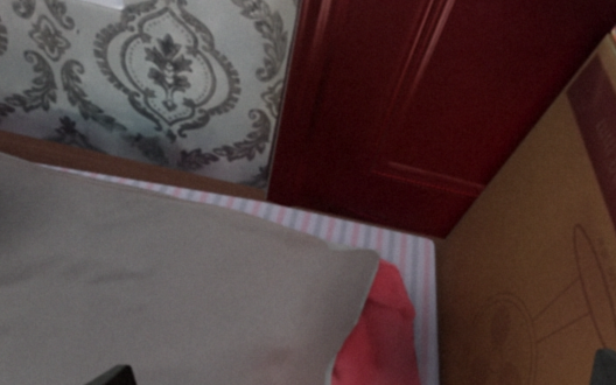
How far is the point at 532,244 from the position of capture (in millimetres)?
619

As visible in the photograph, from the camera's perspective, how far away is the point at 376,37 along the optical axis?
0.66 meters

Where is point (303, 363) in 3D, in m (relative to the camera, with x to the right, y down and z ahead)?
(-0.004, 0.249, 0.724)

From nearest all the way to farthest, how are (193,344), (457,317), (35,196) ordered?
1. (193,344)
2. (457,317)
3. (35,196)

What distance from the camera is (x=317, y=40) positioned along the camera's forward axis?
26.36 inches

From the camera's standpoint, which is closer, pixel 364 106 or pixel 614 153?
pixel 614 153

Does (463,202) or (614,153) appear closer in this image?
(614,153)

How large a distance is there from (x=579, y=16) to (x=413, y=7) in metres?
0.21

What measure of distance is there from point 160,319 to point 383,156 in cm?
42.4

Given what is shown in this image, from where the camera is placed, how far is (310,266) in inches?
32.68

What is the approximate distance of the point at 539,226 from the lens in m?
0.61

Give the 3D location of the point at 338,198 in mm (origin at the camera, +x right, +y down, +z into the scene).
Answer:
(60, 12, 915)

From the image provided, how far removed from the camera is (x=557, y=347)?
1.710 feet

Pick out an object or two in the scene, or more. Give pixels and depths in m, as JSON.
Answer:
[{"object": "pink blanket", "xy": [383, 351], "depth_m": 0.766}]

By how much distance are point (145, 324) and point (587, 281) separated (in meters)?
0.58

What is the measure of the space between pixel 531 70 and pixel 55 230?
29.54 inches

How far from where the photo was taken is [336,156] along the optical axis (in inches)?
32.93

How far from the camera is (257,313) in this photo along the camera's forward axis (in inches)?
30.05
